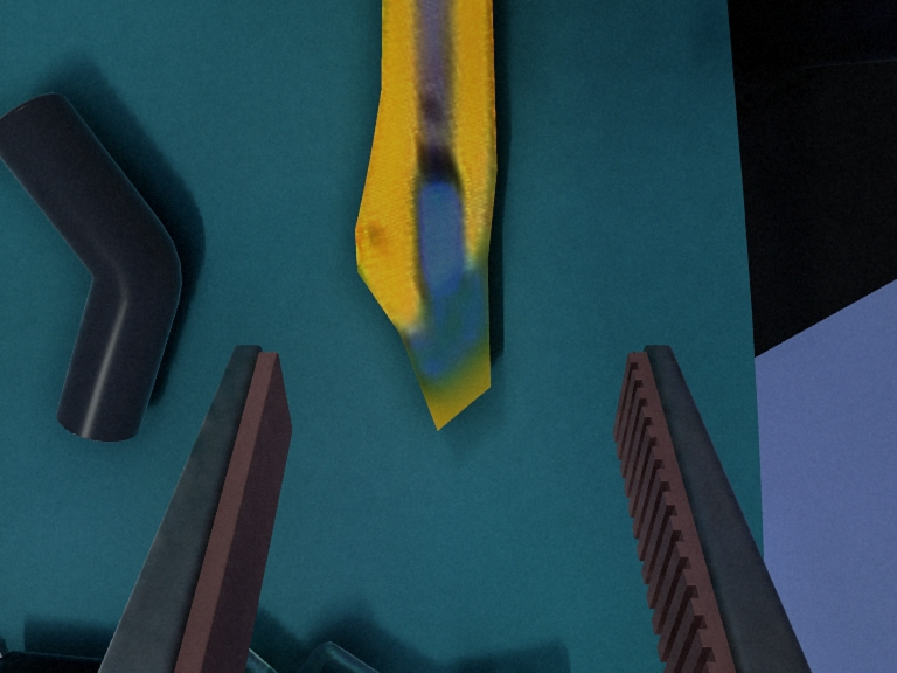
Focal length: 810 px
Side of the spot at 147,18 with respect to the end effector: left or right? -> Left
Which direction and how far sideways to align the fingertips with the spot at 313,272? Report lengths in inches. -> 1.5 in left
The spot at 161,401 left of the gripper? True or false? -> True
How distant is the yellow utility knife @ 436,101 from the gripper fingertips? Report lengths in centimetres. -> Around 9.2 cm
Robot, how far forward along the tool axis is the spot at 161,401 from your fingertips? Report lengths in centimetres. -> Around 6.8 cm
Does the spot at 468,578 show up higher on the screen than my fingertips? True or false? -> False
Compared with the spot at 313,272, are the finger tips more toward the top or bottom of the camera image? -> Bottom
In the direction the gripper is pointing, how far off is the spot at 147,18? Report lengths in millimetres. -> Around 112 mm
